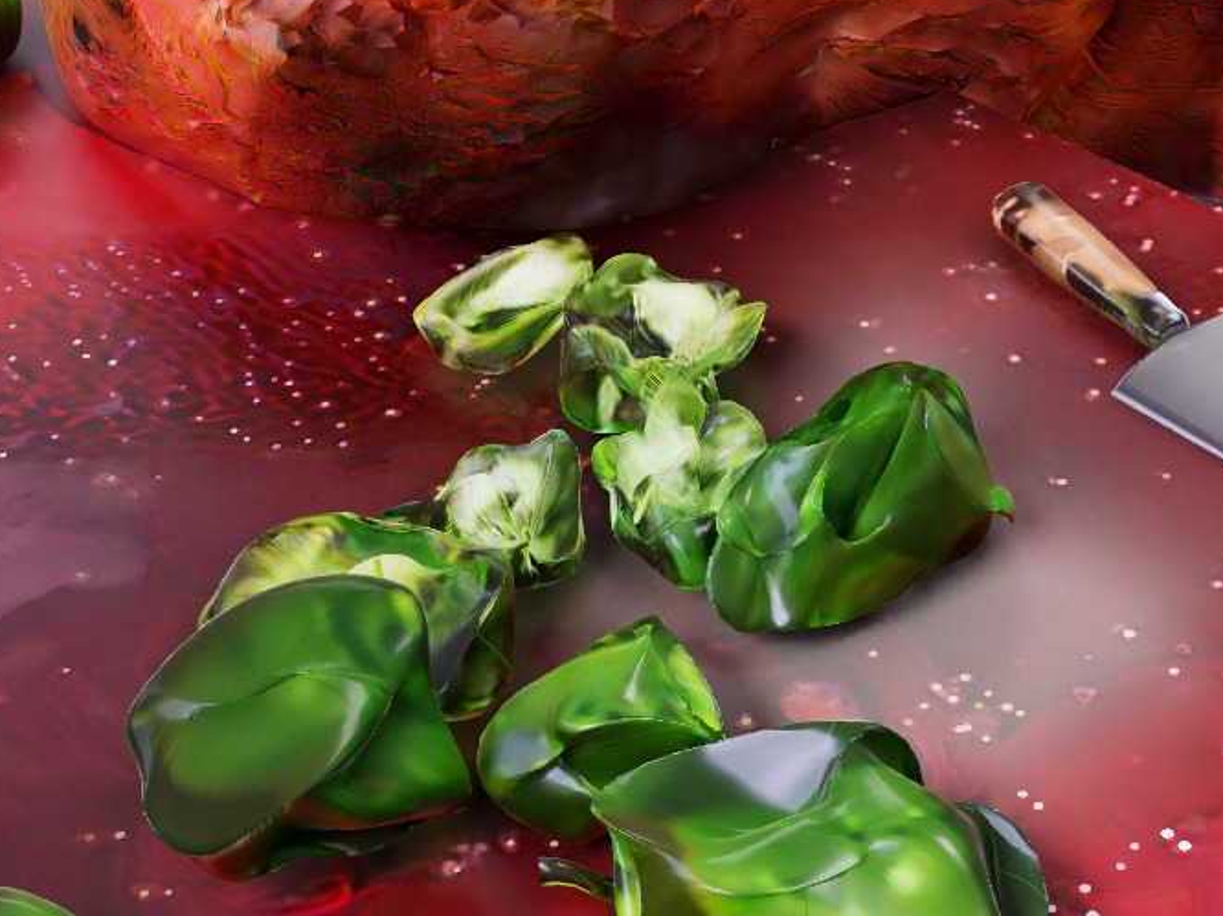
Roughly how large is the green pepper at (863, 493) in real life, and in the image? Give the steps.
Physical span ≈ 10.9 cm
Edges: (707, 588), (974, 426)
Apparent span = sqrt((974 - 707)^2 + (588 - 426)^2) = 312 px
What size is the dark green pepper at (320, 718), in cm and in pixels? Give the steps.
Physical span ≈ 9.3 cm
Edges: (137, 766), (433, 689)
Apparent span = sqrt((433 - 137)^2 + (766 - 689)^2) = 306 px
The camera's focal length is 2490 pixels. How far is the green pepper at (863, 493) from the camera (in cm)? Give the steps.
Distance = focal length * physical span / apparent span = 2490 * 10.9 / 312 = 87.0 cm
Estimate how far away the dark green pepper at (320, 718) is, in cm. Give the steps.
Distance = focal length * physical span / apparent span = 2490 * 9.3 / 306 = 75.7 cm
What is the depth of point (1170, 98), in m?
1.223
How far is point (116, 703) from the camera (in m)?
0.858
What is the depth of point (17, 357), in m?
1.052
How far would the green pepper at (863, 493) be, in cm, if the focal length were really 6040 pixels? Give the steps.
Distance = focal length * physical span / apparent span = 6040 * 10.9 / 312 = 211.0 cm
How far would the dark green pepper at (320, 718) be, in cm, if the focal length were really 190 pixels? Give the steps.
Distance = focal length * physical span / apparent span = 190 * 9.3 / 306 = 5.8 cm
